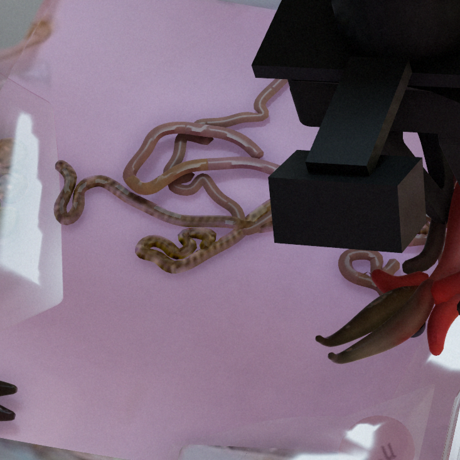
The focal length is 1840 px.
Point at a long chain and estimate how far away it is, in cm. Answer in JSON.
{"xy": [149, 144], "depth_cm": 78.6}
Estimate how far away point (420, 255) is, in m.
0.684
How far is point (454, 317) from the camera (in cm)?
67.5
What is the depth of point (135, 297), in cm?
76.5
